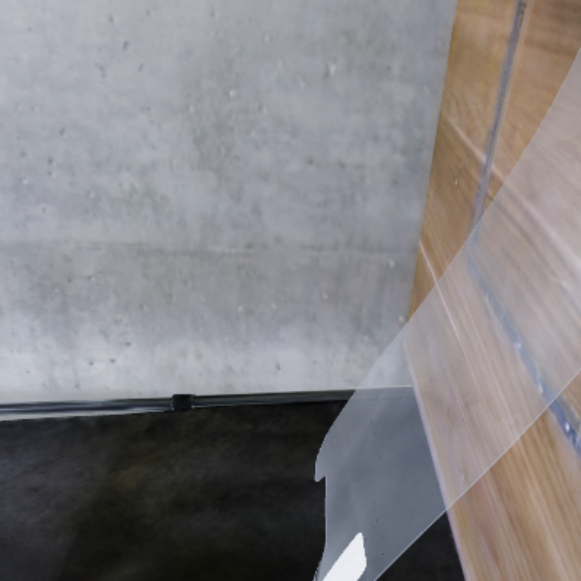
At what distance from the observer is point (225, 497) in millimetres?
712

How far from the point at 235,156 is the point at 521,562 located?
1.902 ft

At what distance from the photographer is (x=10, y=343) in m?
0.945

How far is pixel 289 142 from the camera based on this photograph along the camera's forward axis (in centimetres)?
80.6

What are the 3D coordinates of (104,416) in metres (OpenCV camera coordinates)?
(-0.270, 0.185, 0.867)

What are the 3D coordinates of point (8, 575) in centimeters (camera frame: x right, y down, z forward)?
(-29.1, 29.4, 59.6)

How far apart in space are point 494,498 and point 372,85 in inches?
19.81

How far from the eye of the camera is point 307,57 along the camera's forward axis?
762 mm

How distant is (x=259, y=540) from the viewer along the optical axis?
0.649 m

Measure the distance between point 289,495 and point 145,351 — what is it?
1.169 feet

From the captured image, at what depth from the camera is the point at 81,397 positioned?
99.1 cm

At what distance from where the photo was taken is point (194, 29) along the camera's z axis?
750 mm

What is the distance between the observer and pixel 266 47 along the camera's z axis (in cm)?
75.7

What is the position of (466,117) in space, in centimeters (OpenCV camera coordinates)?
(17.9, -17.3, 65.8)

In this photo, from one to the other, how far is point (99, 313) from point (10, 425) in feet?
0.671

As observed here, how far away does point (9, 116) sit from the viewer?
2.604 ft
